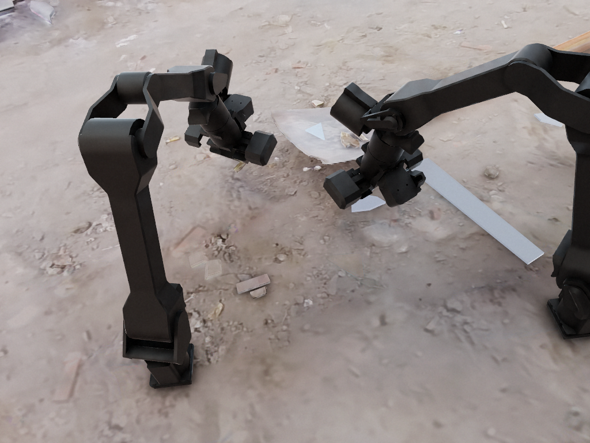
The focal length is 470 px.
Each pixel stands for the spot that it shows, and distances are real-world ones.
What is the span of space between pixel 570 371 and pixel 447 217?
32.9 centimetres

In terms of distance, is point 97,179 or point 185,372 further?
point 185,372

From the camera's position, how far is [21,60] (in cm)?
151.9

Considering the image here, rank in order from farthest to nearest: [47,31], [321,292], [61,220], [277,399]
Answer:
[47,31] > [61,220] > [321,292] > [277,399]

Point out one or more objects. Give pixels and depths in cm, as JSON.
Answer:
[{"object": "rectangular block", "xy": [260, 280], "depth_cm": 84.1}, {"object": "long blue-grey strip", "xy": [431, 172], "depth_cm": 97.9}]

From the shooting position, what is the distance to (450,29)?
4.511 ft

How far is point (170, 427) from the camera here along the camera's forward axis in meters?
0.691

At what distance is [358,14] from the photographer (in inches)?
58.50

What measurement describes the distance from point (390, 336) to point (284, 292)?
19.5 cm

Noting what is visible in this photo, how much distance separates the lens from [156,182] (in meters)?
1.059

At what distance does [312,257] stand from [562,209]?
477 millimetres

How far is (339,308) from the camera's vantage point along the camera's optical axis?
0.794 meters

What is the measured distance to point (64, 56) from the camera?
1513 mm

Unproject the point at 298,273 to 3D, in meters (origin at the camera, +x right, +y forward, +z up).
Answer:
(0.007, 0.851, -0.094)

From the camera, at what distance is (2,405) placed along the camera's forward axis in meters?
0.734

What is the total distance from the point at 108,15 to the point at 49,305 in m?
1.274

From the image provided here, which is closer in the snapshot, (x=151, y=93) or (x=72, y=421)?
(x=151, y=93)

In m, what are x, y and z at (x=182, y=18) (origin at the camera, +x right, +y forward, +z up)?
(-0.380, 1.592, 0.682)
